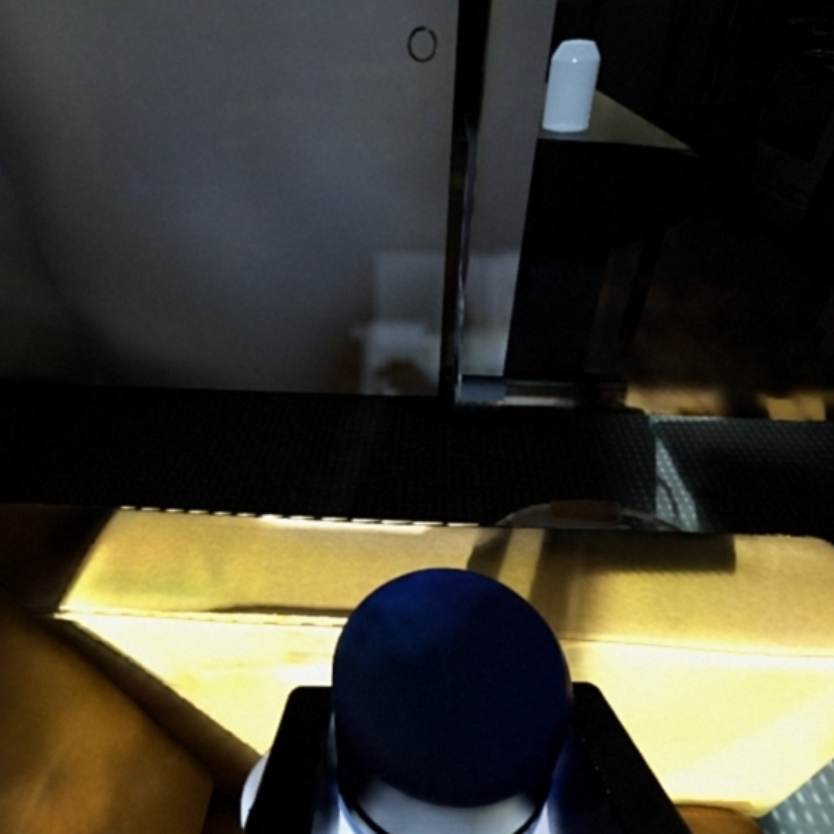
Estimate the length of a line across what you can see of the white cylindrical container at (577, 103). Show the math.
Real span ≈ 12.2 cm
Edge pixels: (548, 83), (595, 89)
Span in pixels = √((595 − 548)² + (89 − 83)²) = 47 px
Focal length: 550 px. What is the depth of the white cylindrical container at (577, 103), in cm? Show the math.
Distance from the camera = focal length × real span ÷ span in pixels = 550 × 12.2 ÷ 47 = 142.8 cm
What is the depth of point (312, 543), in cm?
41.0
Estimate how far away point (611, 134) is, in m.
1.455
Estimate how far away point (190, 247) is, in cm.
152.3
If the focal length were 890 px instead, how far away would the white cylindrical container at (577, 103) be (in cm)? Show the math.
Distance from the camera = focal length × real span ÷ span in pixels = 890 × 12.2 ÷ 47 = 231.0 cm
